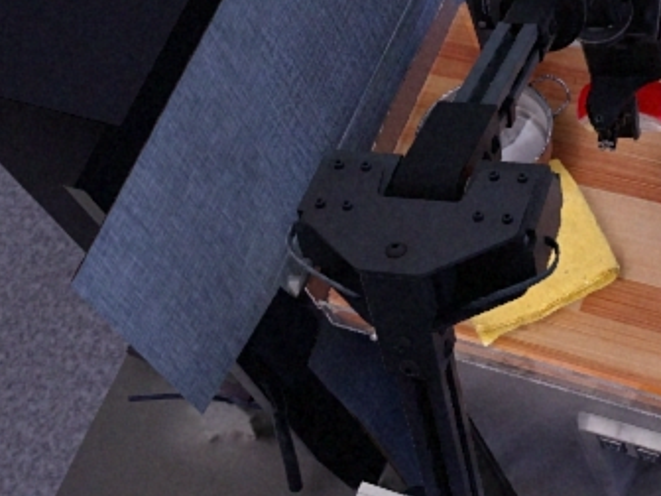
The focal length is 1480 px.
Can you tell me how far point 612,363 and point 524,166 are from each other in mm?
380

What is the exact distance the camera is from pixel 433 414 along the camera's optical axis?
629 mm

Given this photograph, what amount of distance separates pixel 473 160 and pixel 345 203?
60 millimetres

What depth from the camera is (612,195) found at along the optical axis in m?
1.008

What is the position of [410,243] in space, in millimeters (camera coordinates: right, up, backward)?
(31, 2, -578)

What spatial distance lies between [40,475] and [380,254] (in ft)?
4.126

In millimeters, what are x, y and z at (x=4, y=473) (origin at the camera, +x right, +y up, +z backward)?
(-384, -266, -1769)

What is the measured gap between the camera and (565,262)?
0.984 meters

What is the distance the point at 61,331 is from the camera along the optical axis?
1.841m

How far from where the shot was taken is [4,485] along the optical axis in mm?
1761

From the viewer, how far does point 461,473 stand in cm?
65.3

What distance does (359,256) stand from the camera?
1.898 feet

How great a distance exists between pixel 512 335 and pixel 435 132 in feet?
1.219

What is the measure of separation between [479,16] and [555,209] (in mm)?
198

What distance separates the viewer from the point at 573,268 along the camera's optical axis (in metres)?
0.980

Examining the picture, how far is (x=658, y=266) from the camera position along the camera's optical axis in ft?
3.190

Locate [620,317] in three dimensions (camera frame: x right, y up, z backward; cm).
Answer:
(19.0, -4.6, -96.3)
